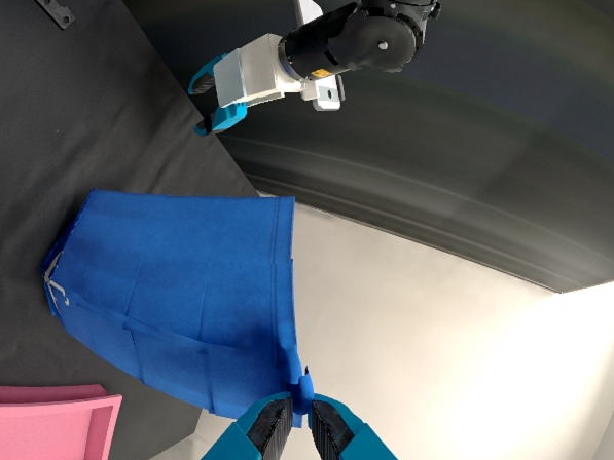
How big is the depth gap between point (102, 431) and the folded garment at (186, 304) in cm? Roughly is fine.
15 centimeters
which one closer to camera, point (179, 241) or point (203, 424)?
Point (179, 241)
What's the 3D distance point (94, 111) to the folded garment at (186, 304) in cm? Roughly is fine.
34 centimeters
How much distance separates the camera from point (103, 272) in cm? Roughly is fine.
23 centimeters
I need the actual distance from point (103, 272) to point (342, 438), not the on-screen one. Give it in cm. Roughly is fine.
28 centimeters
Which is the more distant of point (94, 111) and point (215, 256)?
Point (94, 111)
